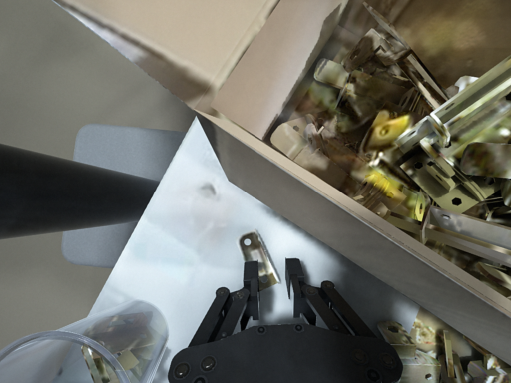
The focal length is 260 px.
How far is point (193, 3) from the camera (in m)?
0.069
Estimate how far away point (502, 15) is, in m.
0.126
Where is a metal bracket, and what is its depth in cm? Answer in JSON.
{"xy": [265, 266], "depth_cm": 18.1}
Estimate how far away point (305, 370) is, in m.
0.100
